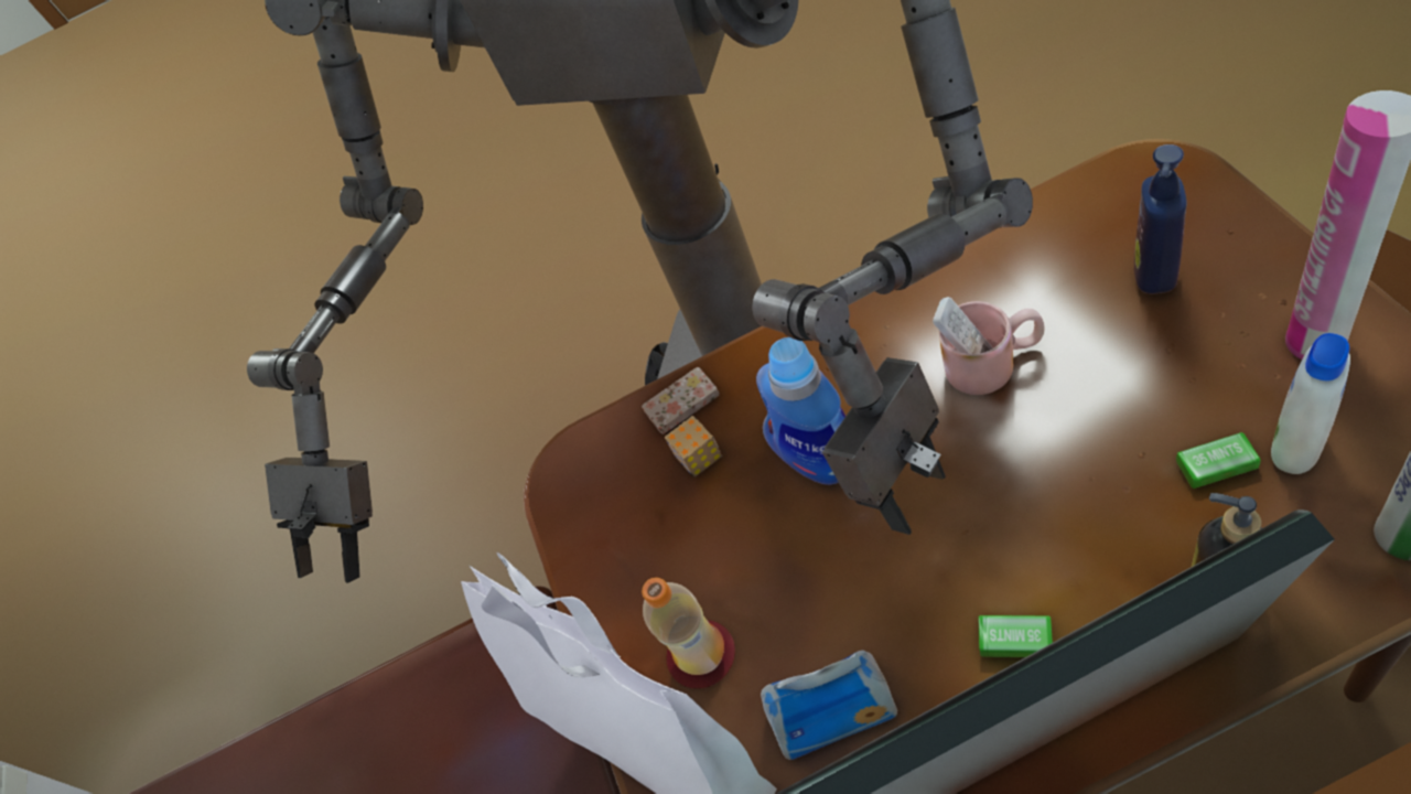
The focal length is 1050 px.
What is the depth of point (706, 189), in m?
1.664
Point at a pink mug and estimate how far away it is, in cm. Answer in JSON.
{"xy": [998, 329], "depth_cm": 148.8}
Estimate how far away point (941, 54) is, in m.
1.242
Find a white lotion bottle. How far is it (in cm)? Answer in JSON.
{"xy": [1302, 421], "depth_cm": 122.2}
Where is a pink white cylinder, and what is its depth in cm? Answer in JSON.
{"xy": [1341, 237], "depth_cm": 120.4}
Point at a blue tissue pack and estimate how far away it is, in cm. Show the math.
Location: (837, 698)
Edges: (771, 725), (885, 679)
Size in the image = sqrt((885 - 771)**2 + (725 - 679)**2) = 123 px
True size ~ 14.5 cm
Depth = focal length * true size / size in the image = 1050 * 14.5 / 123 = 123.8 cm
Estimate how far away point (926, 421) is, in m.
1.215
